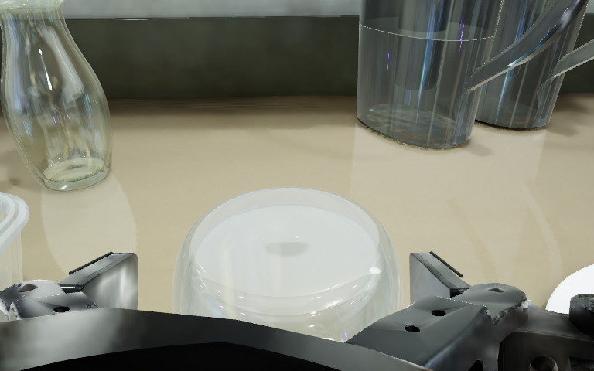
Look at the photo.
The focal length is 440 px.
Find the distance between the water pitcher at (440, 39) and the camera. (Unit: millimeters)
It's 411 mm away.
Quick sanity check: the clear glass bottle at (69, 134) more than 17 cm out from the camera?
yes
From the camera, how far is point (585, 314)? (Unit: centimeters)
Its depth is about 8.5 cm.
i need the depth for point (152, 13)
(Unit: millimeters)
Somewhere near 599 mm.
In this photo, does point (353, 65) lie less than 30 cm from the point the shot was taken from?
no
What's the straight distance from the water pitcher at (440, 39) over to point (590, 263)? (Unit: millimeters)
Roughly 229 mm in a straight line.
